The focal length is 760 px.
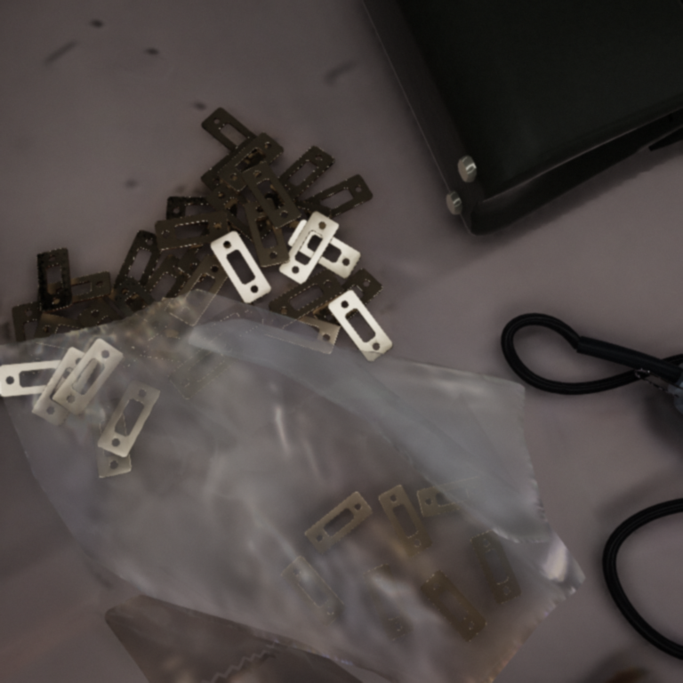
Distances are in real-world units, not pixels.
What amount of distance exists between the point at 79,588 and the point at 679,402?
0.299 metres

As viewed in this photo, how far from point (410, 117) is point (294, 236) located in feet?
0.326

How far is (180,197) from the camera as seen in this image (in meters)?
0.407

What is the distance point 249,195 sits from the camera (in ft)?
1.352

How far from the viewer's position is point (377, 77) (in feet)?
1.431

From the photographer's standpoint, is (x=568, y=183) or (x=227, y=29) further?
(x=227, y=29)

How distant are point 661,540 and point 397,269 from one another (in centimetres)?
18.7

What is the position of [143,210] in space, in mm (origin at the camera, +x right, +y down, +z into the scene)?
(-106, -70, 407)

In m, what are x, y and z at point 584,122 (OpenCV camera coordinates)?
(0.111, -0.100, 0.348)

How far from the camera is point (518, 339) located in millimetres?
394

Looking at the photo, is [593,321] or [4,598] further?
[593,321]

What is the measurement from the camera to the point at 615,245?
41.2cm

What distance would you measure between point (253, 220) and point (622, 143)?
0.646ft

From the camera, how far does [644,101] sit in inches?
14.17

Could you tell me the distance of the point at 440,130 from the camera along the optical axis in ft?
1.242

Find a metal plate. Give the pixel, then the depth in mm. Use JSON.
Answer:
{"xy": [233, 220], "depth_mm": 399}

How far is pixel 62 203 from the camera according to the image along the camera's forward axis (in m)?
0.406

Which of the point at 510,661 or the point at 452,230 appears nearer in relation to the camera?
the point at 510,661
